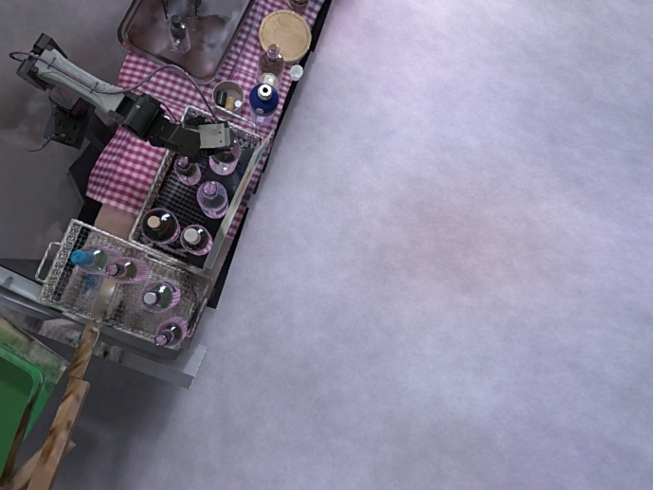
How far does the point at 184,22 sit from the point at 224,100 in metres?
0.27

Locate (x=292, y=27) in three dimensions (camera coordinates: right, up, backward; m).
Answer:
(-0.103, 0.655, -1.675)

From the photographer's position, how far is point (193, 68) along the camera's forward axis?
5.443 feet

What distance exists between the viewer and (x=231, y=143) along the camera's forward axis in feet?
4.11

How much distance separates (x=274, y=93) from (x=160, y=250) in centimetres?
54.2

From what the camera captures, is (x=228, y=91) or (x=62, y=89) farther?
(x=228, y=91)

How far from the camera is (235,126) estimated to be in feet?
5.09

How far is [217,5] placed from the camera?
5.510 ft

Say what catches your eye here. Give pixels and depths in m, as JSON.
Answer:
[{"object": "dark bottle", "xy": [161, 235], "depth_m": 1.422}, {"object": "small bottle", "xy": [179, 37], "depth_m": 1.543}]

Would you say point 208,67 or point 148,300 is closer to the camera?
point 148,300

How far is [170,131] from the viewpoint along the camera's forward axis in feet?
3.77

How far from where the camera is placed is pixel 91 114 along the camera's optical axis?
1610 mm

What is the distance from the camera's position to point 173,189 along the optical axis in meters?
1.59

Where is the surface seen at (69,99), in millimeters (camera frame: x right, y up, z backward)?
(-638, 362, -1395)

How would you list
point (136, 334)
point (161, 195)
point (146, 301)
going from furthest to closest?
point (161, 195), point (136, 334), point (146, 301)

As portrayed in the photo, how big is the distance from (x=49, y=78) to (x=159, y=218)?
399 mm

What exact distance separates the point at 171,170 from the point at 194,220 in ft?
0.52

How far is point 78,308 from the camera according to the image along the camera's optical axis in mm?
1536
